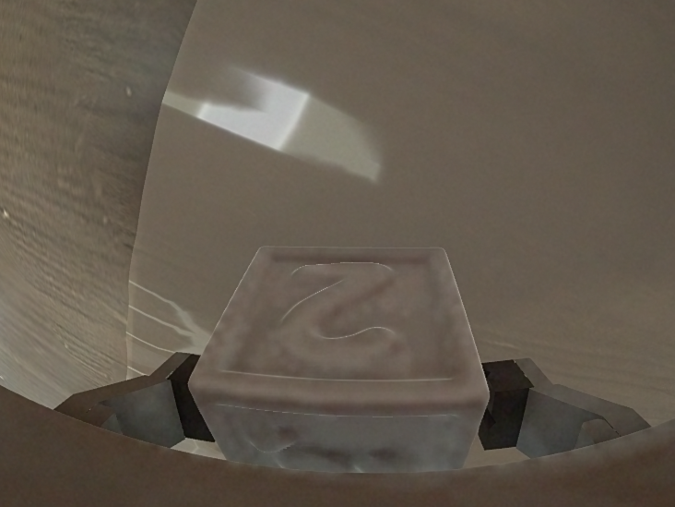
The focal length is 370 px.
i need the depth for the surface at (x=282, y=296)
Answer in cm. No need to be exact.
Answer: approximately 8 cm
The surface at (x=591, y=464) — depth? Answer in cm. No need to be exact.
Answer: approximately 3 cm
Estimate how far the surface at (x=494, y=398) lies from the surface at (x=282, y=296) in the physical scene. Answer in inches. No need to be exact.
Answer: approximately 2 in
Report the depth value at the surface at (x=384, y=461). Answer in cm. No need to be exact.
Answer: approximately 6 cm
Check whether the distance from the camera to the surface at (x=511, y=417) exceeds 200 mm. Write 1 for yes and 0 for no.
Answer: 0
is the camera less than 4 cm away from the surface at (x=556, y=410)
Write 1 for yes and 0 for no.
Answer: 0
